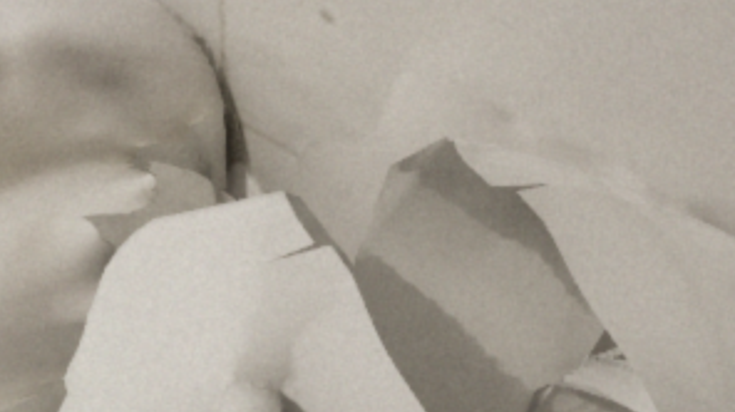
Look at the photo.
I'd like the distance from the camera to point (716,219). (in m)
0.178m
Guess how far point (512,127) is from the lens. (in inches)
8.0in
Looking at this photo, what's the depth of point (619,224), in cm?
10.0cm
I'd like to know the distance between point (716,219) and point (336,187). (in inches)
6.1in
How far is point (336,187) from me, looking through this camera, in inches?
11.0in
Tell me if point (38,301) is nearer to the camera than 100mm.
no
